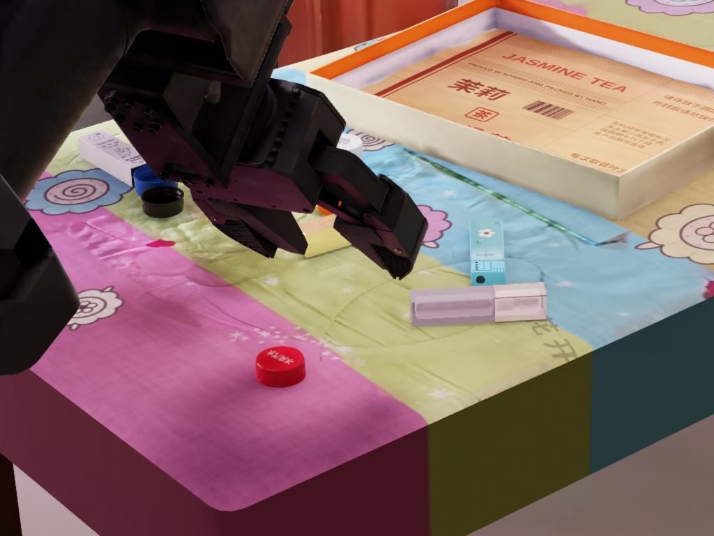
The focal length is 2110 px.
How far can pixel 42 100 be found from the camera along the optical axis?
867 mm

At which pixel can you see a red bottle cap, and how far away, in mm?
(290, 361), 1286 mm

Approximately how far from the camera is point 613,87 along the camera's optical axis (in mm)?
1667

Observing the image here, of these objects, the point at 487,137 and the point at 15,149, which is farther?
the point at 487,137

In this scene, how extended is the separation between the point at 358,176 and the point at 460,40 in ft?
2.170

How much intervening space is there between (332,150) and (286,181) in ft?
0.125

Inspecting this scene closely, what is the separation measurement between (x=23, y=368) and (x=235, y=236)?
1.426 feet

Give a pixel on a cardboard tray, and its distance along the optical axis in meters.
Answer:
[512, 98], 1.655 meters

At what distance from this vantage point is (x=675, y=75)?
1.678 m

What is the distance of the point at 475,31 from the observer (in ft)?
5.828

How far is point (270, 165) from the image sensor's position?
109.1cm

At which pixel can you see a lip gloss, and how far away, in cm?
(443, 308), 133.7 cm

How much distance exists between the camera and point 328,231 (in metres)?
1.433

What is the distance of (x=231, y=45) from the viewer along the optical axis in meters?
0.943

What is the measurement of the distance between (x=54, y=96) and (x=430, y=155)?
722mm

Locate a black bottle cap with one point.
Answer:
(155,196)

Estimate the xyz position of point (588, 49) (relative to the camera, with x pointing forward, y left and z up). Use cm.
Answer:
(173.0, -19.0, 17.9)

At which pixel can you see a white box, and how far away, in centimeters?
[102,155], 156.2 centimeters

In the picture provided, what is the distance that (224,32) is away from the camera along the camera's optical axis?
0.931 metres

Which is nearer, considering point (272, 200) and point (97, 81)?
point (97, 81)

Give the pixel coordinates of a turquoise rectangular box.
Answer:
[482,239]

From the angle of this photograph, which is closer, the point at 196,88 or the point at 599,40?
the point at 196,88

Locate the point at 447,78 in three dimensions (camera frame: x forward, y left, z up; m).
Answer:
(1.695, -0.072, 0.152)
